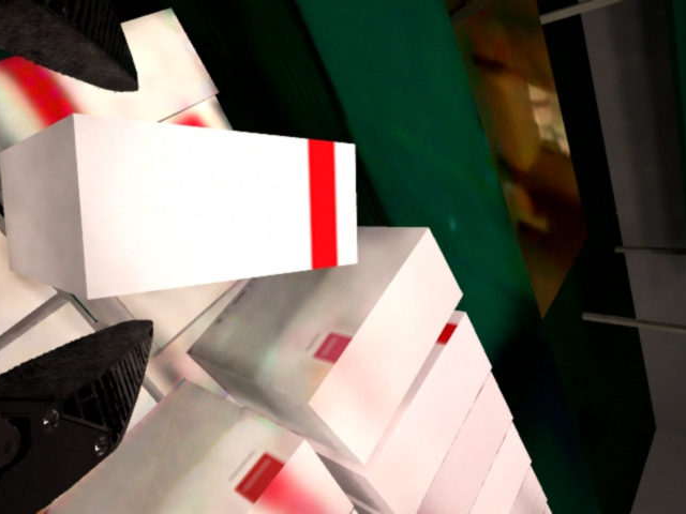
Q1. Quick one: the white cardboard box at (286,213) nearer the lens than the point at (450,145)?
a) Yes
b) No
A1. a

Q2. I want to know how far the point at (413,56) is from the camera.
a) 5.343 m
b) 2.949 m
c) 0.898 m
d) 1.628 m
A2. c

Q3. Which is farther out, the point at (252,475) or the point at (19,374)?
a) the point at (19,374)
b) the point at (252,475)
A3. b

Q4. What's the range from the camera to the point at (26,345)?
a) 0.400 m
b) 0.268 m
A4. b

